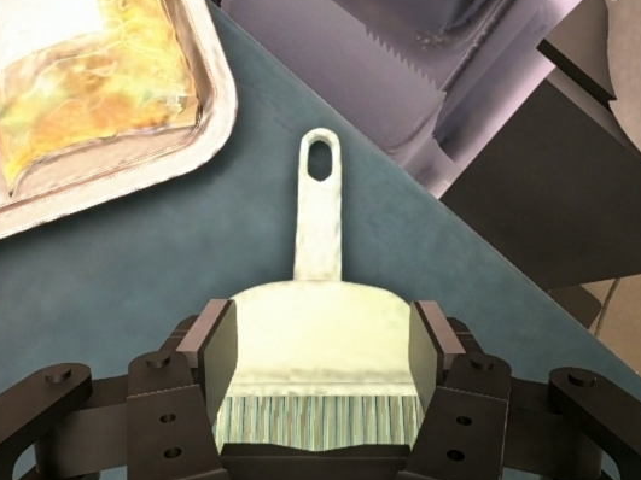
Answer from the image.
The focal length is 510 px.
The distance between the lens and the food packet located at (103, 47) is 24 centimetres.
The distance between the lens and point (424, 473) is 7 centimetres.
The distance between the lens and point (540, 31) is 66 centimetres.
